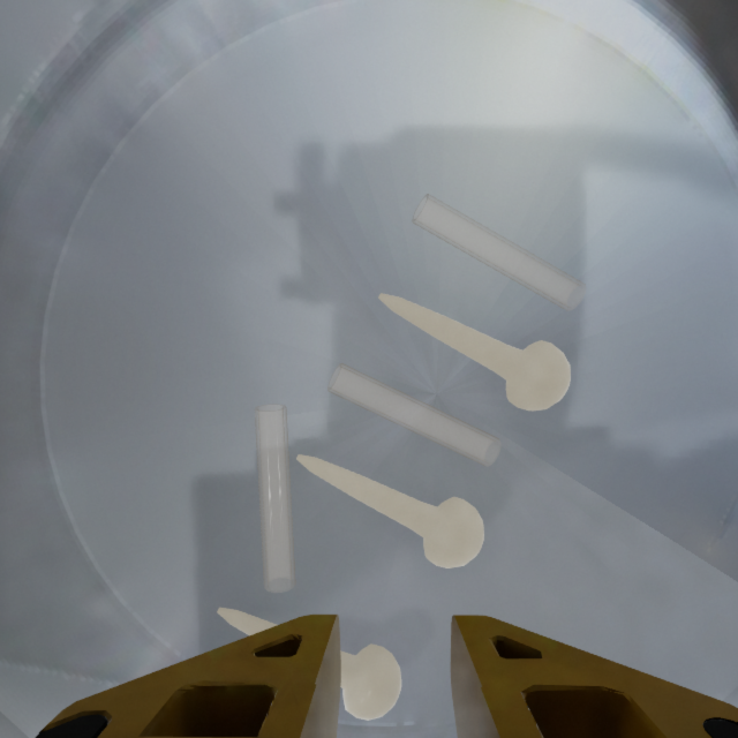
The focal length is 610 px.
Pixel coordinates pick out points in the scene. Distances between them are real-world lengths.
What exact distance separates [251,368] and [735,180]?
118 millimetres

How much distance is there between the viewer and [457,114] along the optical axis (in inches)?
5.10

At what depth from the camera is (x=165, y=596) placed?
13.7 centimetres

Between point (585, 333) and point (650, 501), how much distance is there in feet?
0.158

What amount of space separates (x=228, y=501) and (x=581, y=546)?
8.8cm

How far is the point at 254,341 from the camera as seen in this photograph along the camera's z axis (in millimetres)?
131

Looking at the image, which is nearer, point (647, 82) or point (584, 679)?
point (584, 679)

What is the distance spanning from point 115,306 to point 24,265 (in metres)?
0.018

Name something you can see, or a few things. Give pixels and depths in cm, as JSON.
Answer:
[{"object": "clear tube", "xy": [269, 479], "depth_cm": 12.9}]

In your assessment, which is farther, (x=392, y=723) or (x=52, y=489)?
(x=392, y=723)

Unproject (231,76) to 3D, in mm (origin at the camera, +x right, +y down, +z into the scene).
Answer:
(-27, -58, 120)

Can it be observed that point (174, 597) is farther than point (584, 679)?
Yes

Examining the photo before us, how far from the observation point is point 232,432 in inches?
5.25

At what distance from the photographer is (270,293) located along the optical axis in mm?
129

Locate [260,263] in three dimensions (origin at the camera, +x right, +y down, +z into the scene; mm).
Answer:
(-23, -22, 128)

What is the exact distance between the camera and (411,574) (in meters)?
0.147

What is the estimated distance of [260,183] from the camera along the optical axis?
125mm

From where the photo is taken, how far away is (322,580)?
14.3 cm
